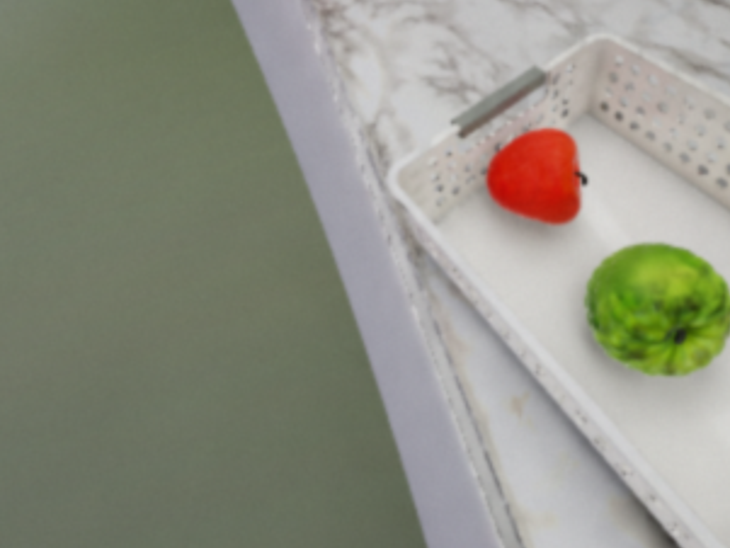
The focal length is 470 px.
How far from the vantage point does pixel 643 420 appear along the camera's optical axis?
27.9cm

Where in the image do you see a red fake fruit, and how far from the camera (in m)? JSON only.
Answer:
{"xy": [527, 173], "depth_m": 0.291}

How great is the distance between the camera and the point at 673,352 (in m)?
0.244

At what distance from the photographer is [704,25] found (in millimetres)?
379

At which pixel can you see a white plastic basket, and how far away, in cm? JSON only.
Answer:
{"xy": [702, 457], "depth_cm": 26.6}

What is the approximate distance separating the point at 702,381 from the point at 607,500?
89 mm

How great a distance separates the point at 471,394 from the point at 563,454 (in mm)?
61

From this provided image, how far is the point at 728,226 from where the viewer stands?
0.304m

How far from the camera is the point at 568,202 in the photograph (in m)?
0.290

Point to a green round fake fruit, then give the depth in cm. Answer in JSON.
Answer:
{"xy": [656, 299], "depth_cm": 23.5}

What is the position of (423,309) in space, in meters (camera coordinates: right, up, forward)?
(0.052, -0.019, 0.371)

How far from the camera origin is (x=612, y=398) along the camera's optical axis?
0.288m

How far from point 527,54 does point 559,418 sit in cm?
33.2

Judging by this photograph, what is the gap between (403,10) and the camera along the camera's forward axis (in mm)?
486

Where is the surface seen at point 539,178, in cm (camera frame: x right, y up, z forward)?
(11.9, 6.6, 28.7)

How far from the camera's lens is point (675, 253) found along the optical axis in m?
0.242
